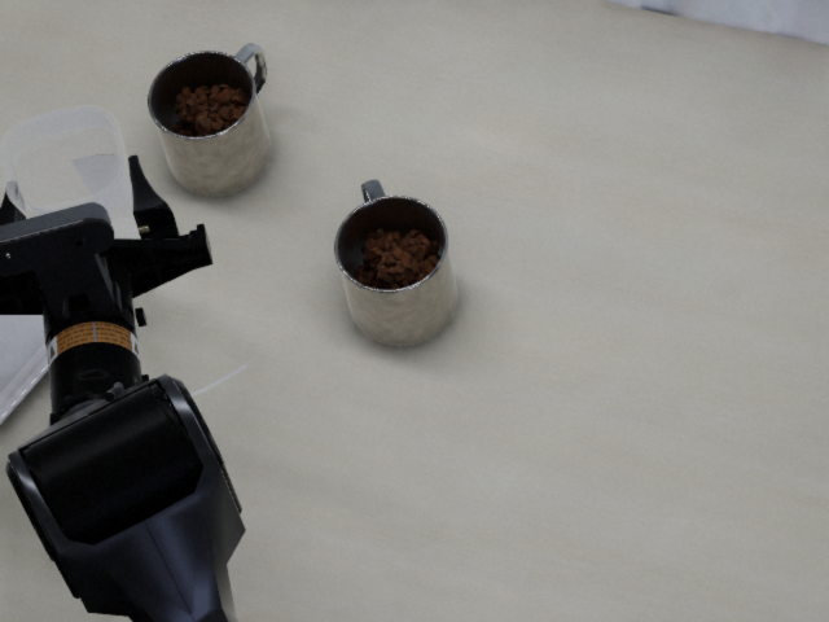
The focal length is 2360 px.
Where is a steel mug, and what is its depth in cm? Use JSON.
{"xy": [213, 162], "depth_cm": 175.8}
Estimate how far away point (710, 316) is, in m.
1.698
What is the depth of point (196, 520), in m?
1.152
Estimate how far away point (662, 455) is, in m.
1.646
